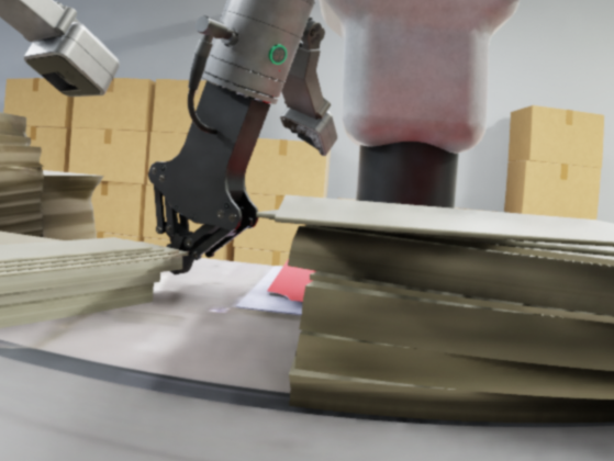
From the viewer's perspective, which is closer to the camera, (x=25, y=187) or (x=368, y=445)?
(x=368, y=445)

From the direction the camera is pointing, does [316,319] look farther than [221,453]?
Yes

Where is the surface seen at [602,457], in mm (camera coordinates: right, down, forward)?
(109, 83, 167)

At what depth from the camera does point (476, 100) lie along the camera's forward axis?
1.981 ft

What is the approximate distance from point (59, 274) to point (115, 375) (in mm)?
92

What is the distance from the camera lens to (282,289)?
0.402m

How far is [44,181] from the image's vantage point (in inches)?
28.80

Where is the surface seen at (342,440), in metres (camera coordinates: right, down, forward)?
(0.014, 0.073, 0.180)

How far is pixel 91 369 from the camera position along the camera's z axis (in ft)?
0.716

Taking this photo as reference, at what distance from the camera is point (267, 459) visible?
0.532ft

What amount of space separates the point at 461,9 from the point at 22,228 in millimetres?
629

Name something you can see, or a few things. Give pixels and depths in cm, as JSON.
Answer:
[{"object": "beige panel", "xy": [528, 233], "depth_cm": 22.0}]

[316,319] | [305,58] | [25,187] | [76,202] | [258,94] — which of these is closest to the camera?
[316,319]

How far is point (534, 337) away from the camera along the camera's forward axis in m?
0.198

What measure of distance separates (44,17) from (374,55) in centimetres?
43.1

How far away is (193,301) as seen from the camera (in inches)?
14.11

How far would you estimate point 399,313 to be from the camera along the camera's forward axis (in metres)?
0.212

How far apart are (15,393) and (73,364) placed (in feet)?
0.143
